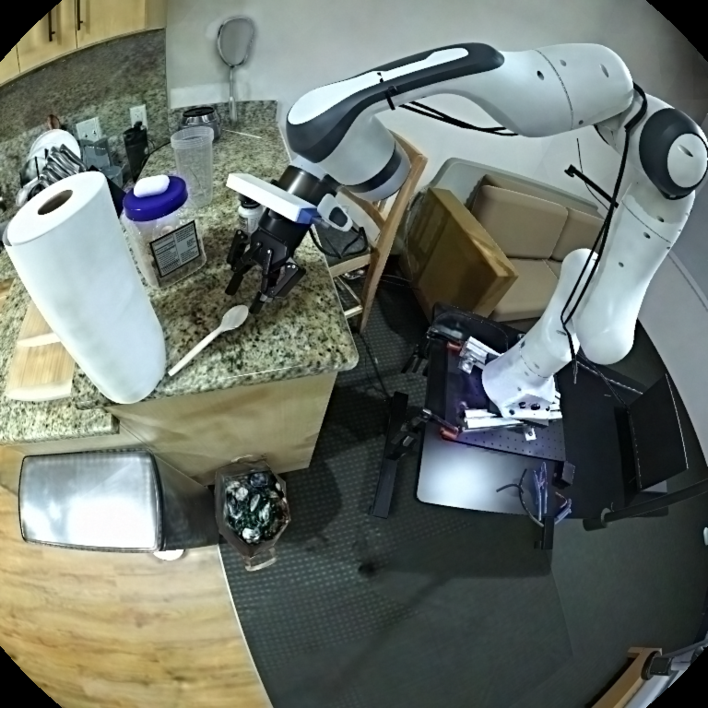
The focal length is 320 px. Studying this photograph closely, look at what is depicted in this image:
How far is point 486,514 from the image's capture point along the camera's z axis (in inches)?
52.33

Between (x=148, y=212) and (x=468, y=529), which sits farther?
(x=468, y=529)

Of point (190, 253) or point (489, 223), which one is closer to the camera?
point (190, 253)

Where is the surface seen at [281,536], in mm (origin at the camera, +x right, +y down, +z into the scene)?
(-300, 754, 1137)

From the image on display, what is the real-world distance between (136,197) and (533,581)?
206.4 cm

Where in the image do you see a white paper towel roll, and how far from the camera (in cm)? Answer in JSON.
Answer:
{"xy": [89, 288], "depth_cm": 25.0}

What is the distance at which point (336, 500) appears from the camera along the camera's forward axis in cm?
126.6

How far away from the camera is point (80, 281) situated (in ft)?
0.775

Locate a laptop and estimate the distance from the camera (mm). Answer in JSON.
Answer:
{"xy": [653, 417], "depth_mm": 728}

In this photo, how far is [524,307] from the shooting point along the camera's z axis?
1500 mm

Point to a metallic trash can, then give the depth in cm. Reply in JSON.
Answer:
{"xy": [100, 506], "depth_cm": 51.6}

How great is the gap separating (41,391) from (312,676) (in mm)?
1388

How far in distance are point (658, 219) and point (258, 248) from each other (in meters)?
0.596

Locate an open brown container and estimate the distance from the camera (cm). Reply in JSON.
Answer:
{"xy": [234, 531], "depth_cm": 94.7}

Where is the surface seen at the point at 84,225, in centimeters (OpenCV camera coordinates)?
(-26.6, -12.7, 21.3)

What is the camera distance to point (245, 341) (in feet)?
1.594

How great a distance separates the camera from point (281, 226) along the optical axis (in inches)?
16.29

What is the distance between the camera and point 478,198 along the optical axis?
1.384 meters

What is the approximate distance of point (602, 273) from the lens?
380mm

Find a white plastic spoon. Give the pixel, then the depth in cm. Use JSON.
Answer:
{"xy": [234, 320], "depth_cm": 50.0}

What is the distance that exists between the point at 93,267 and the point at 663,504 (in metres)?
1.178

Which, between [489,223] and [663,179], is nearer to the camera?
[663,179]
